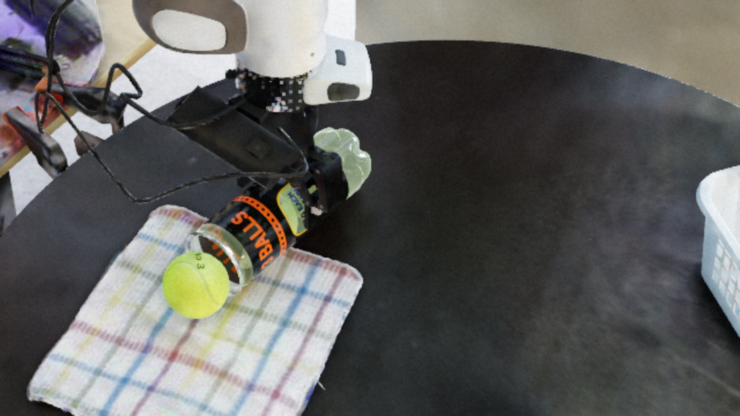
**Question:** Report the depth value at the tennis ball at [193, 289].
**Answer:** about 1.90 m

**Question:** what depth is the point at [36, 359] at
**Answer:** about 1.91 m

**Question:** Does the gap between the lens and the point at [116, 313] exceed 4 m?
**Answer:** no

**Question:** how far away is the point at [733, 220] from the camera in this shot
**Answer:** about 1.97 m

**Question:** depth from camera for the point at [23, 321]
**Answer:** about 1.95 m

